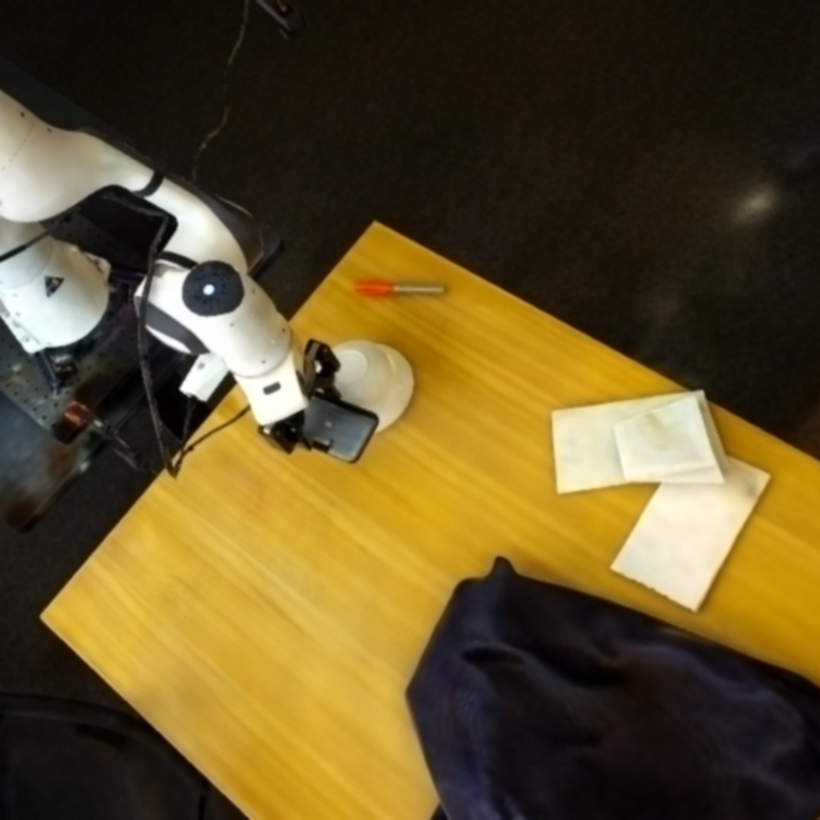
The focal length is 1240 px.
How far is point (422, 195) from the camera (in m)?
2.81
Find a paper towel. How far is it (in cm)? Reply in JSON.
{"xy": [645, 457], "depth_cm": 153.0}
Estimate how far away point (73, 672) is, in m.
2.54
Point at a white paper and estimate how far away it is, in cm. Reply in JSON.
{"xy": [686, 568], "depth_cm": 147.3}
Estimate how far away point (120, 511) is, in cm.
268.0
